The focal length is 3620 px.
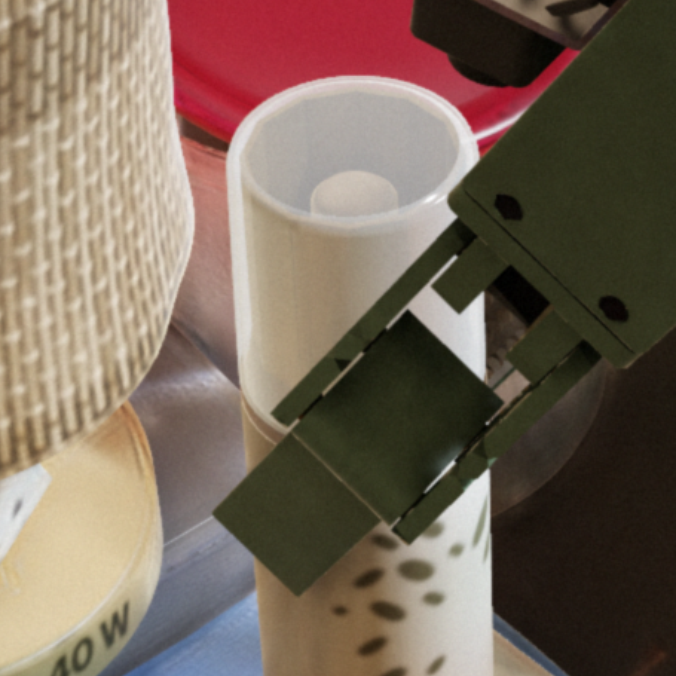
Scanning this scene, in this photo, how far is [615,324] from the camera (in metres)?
0.57

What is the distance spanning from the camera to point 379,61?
954 mm

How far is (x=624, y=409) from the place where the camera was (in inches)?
43.99

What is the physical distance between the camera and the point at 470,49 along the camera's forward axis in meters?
0.60

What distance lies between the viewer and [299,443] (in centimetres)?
66.1

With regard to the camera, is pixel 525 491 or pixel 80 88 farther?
pixel 525 491

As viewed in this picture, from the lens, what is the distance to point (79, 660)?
93.4 cm

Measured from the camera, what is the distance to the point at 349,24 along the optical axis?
956 mm

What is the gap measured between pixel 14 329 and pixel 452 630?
0.496 feet

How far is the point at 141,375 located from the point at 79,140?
0.09 m

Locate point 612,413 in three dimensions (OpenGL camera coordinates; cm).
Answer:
(8.5, -2.3, -111.6)

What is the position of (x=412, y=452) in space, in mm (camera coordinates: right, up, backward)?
(13, -20, -618)

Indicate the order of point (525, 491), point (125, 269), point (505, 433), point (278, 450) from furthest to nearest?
point (525, 491) > point (125, 269) > point (278, 450) > point (505, 433)

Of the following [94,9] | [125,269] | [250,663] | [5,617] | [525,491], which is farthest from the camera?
[525,491]

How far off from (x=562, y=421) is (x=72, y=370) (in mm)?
272

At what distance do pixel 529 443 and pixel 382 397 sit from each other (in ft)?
1.48

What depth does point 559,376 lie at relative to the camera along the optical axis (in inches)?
23.30

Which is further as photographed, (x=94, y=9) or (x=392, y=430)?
(x=94, y=9)

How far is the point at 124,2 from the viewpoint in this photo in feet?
2.58

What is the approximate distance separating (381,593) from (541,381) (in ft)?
0.31

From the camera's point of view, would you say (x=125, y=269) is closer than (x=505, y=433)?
No

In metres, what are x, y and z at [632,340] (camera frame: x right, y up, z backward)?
(0.046, 0.000, -0.572)

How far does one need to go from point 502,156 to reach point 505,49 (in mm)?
41
